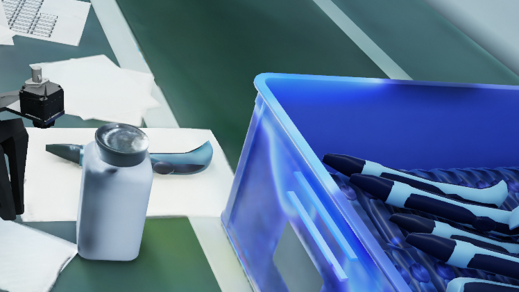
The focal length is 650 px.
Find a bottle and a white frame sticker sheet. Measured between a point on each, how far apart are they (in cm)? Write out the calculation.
Bottle: at (109, 235), depth ≈ 62.1 cm
White frame sticker sheet: at (21, 10), depth ≈ 101.8 cm
Offset in the image plane ≈ 40.3 cm
Depth offset = 101.8 − 62.1 = 39.7 cm
Straight-line distance = √(offset in the image plane² + depth offset²) = √(40.3² + 39.7²) = 56.6 cm
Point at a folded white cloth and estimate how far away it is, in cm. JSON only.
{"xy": [23, 254], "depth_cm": 62.0}
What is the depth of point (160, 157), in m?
0.751
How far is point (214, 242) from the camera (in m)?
0.699
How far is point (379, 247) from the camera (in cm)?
45.8
